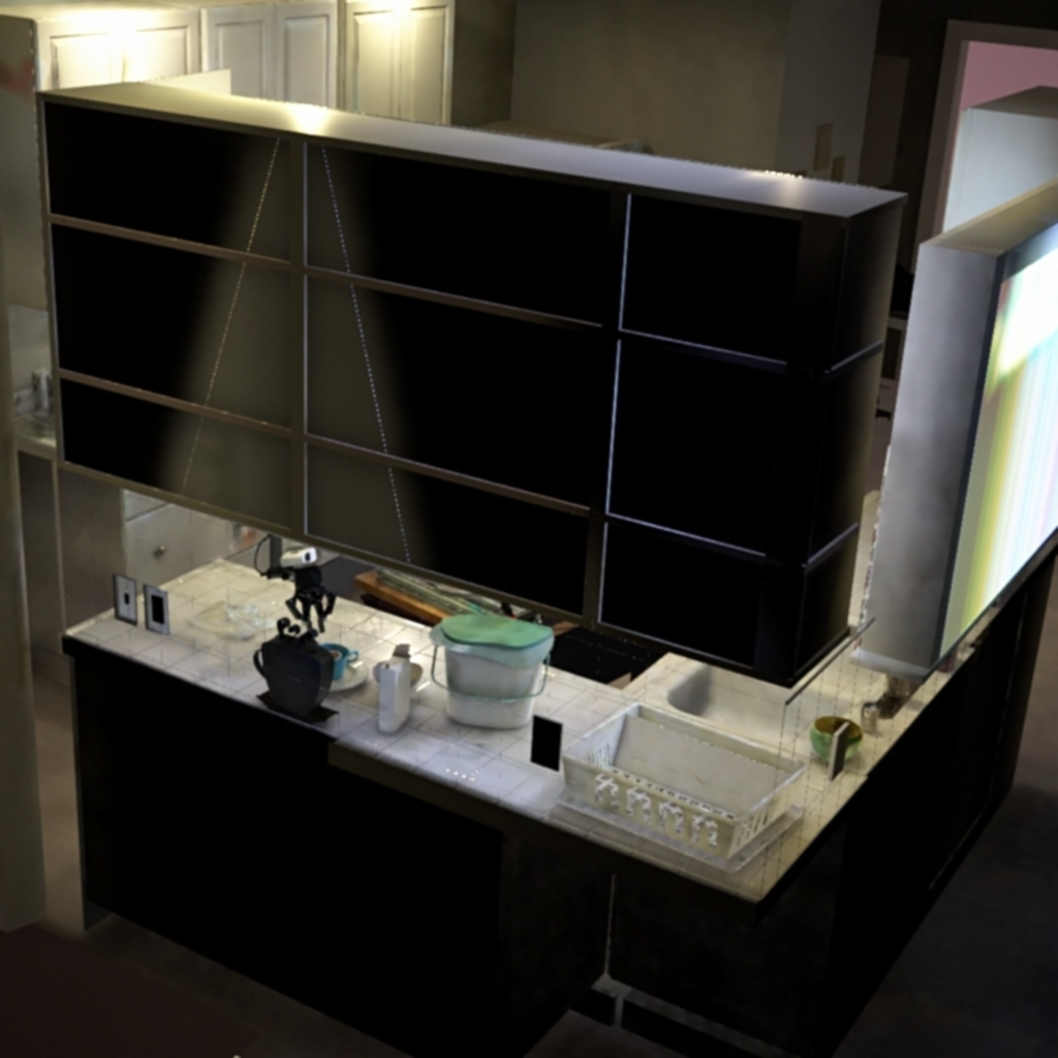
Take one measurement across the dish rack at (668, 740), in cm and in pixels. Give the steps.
Actual span: about 47.2 cm
Edges: (573, 741), (779, 816)
Span in pixels = sqrt((779 - 573)^2 + (816 - 741)^2) = 219 px
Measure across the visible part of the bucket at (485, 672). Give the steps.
Actual span: about 27.4 cm
Edges: (478, 727), (494, 614)
Span in pixels = sqrt((494 - 478)^2 + (727 - 614)^2) = 114 px
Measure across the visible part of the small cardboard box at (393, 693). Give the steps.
Actual span: about 20.8 cm
Edges: (392, 734), (396, 645)
Span in pixels = sqrt((396 - 392)^2 + (734 - 645)^2) = 89 px
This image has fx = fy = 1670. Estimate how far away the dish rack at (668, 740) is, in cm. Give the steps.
Distance = focal length * actual span / span in pixels = 1670 * 47.2 / 219 = 359.9 cm
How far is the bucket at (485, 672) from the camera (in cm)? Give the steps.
Distance = focal length * actual span / span in pixels = 1670 * 27.4 / 114 = 401.4 cm
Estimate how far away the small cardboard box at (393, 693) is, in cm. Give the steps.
Distance = focal length * actual span / span in pixels = 1670 * 20.8 / 89 = 390.3 cm
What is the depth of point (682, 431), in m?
3.14
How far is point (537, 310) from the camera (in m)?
3.24
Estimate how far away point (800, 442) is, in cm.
301.3
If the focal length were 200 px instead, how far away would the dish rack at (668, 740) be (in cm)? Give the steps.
Distance = focal length * actual span / span in pixels = 200 * 47.2 / 219 = 43.1 cm
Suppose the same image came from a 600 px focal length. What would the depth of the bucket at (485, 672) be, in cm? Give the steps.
Distance = focal length * actual span / span in pixels = 600 * 27.4 / 114 = 144.2 cm
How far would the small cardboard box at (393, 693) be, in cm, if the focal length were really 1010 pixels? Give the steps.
Distance = focal length * actual span / span in pixels = 1010 * 20.8 / 89 = 236.0 cm
